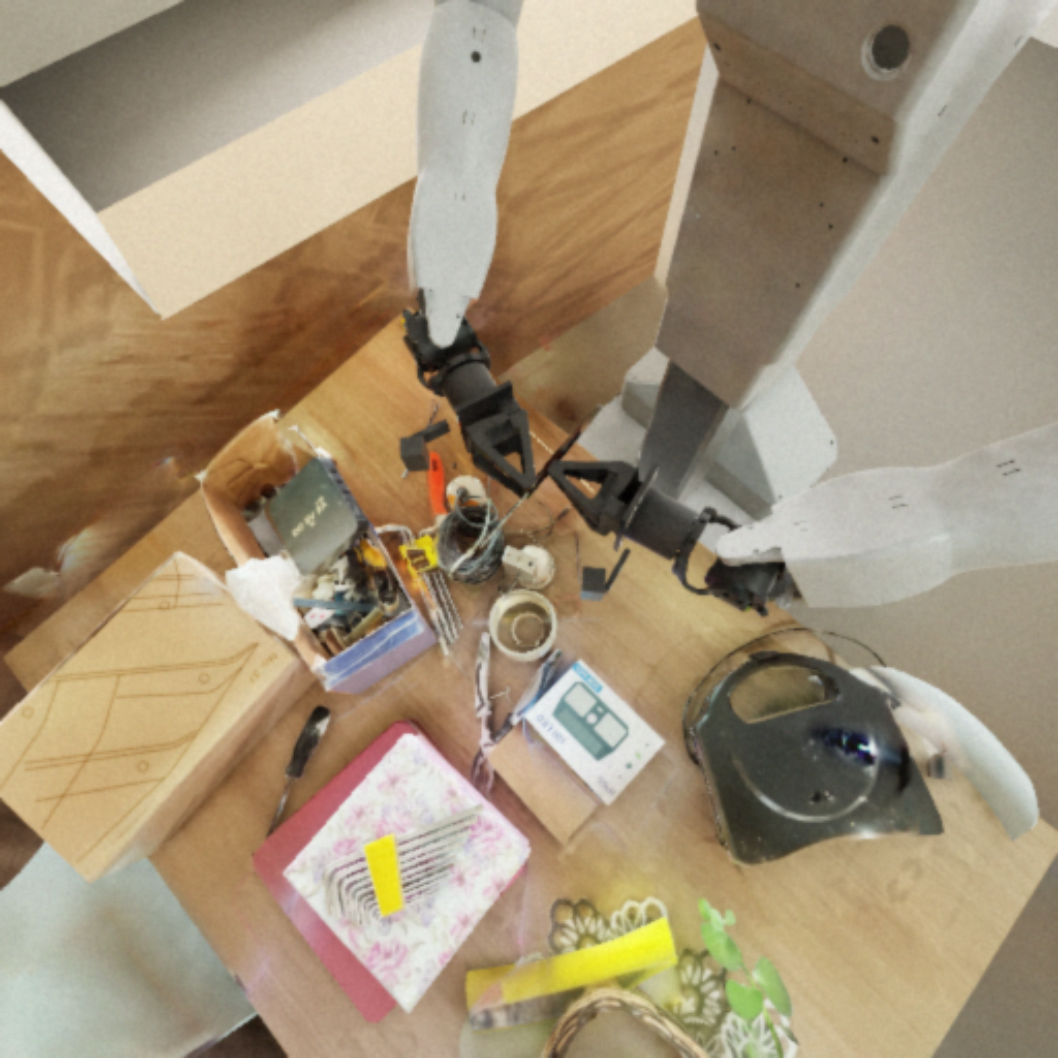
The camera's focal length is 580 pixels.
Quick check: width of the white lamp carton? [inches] 6.8
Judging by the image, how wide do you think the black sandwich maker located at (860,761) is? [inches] 9.4
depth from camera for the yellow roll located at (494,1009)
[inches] 24.7
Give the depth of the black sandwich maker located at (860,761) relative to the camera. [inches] 26.0
